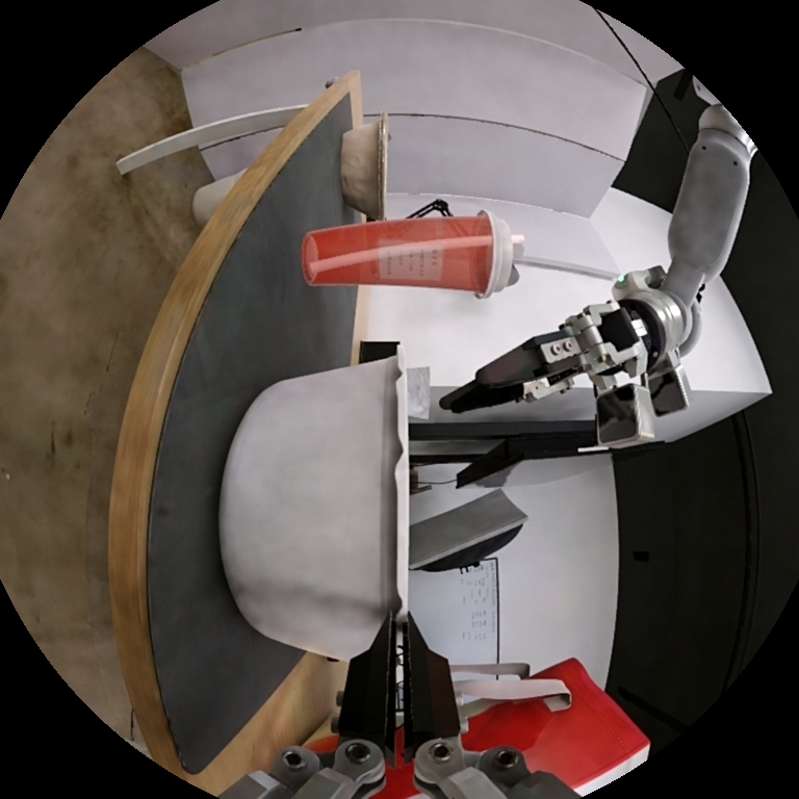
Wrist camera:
How much approach distance remains between the fingertips and the cup lid seen at (x=500, y=245)? I need it in cm. Answer: 13 centimeters
How much approach distance remains between the fingertips and the red drink cup seen at (x=337, y=257)? I need it in cm. Answer: 15 centimeters
For alignment with the red drink cup seen at (x=337, y=257), how should the TCP move sideways and vertically in the tool frame? I need it in cm. Answer: left: 6 centimeters / up: 21 centimeters
In the camera's picture, would you move the gripper up or down to point at the cup lid seen at (x=500, y=245)? Answer: up
Sideways adjustment for the cup lid seen at (x=500, y=245)? I need it in cm. Answer: right: 9 centimeters
